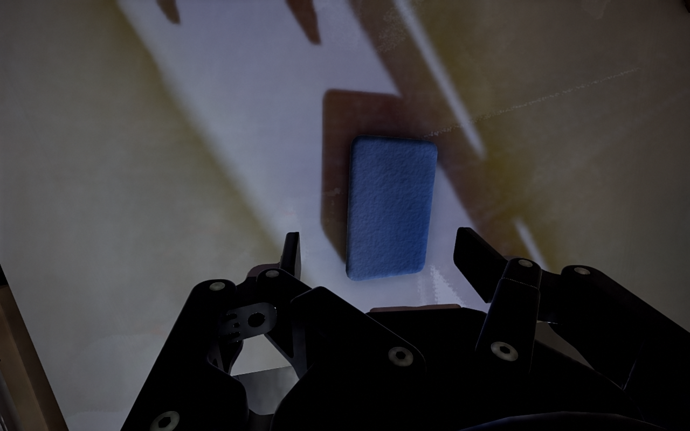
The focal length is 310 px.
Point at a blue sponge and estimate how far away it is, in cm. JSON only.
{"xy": [378, 161], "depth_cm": 21.0}
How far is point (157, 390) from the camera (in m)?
0.068
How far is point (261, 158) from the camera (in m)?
0.230
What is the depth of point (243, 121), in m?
0.225
